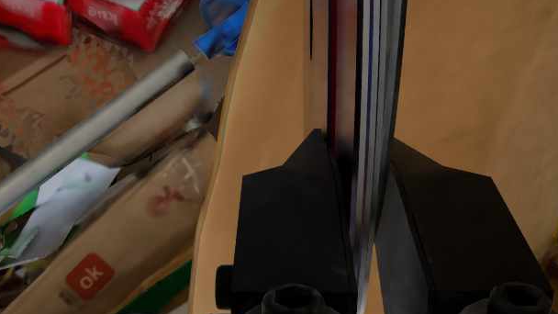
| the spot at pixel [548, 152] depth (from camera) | 50.2 centimeters. |
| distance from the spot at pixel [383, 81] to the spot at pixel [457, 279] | 2.4 centimeters. |
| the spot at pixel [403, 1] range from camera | 8.9 centimeters. |
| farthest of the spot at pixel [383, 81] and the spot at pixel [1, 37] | The spot at pixel [1, 37]. |
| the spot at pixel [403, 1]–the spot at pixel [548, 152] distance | 44.0 centimeters. |
